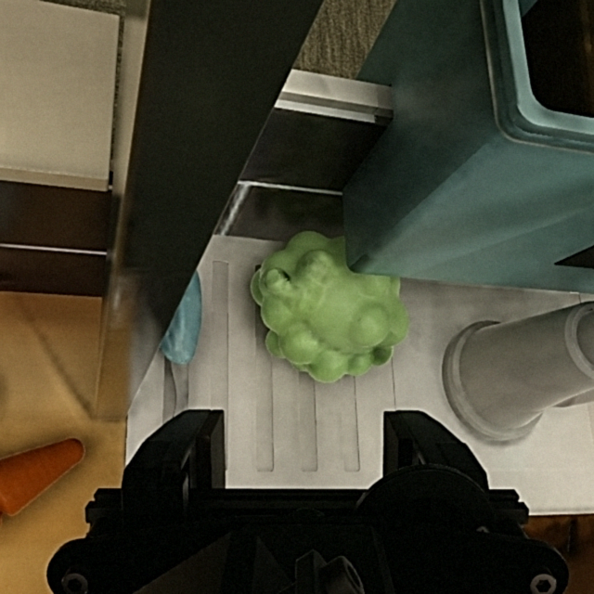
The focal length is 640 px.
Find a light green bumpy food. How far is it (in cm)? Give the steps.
Position in the image: (344, 333)
Edges: (263, 261), (390, 358)
Size in pixels = sqrt((390 - 263)^2 + (358 - 261)^2) = 160 px
Real size: about 6.2 cm
Distance from the camera = focal length * real size / size in pixels = 640 * 6.2 / 160 = 24.8 cm
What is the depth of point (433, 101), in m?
0.159
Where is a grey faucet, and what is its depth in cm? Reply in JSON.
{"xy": [548, 365], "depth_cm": 22.7}
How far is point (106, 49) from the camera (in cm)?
14.8
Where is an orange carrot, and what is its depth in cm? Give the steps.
Position in the image: (34, 466)
Edges: (16, 453), (45, 489)
Size in pixels = sqrt((45 - 16)^2 + (489 - 453)^2) = 46 px
Real size: about 1.5 cm
Distance from the camera = focal length * real size / size in pixels = 640 * 1.5 / 46 = 20.9 cm
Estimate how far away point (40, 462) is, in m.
0.203
